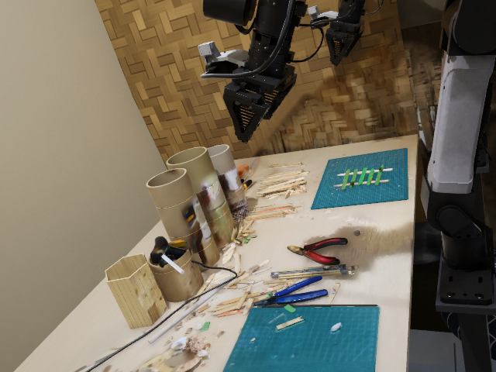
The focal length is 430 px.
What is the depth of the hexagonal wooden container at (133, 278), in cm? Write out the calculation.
Physical span ≈ 14.1 cm
Opposite edges: (120, 258), (151, 326)
Span in pixels = √((151 - 120)² + (326 - 258)²) = 75 px
Distance from the camera = focal length × physical span / span in pixels = 430 × 14.1 / 75 = 80.8 cm
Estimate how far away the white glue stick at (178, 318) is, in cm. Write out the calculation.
Physical span ≈ 16.8 cm
Opposite edges: (148, 342), (221, 285)
Span in pixels = √((221 - 148)² + (342 - 285)²) = 93 px
Distance from the camera = focal length × physical span / span in pixels = 430 × 16.8 / 93 = 77.7 cm
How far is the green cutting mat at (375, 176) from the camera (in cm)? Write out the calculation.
Physical span ≈ 22.0 cm
Opposite edges: (320, 183), (408, 173)
Span in pixels = √((408 - 320)² + (183 - 173)²) = 89 px
Distance from the camera = focal length × physical span / span in pixels = 430 × 22.0 / 89 = 106.3 cm
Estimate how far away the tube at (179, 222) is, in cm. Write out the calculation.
Physical span ≈ 8.4 cm
Opposite edges: (165, 228), (203, 213)
Span in pixels = √((203 - 165)² + (228 - 213)²) = 41 px
Distance from the camera = focal length × physical span / span in pixels = 430 × 8.4 / 41 = 88.1 cm
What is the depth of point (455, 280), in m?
0.66
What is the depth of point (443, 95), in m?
0.59
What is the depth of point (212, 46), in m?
0.64
